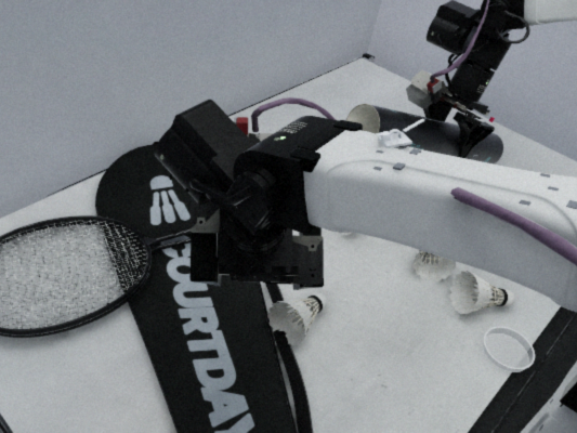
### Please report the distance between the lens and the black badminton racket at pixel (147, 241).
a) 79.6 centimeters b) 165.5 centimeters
a)

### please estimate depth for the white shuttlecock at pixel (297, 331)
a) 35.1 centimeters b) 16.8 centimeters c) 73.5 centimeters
c)

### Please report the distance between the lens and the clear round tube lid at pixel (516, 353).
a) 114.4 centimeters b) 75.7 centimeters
b)

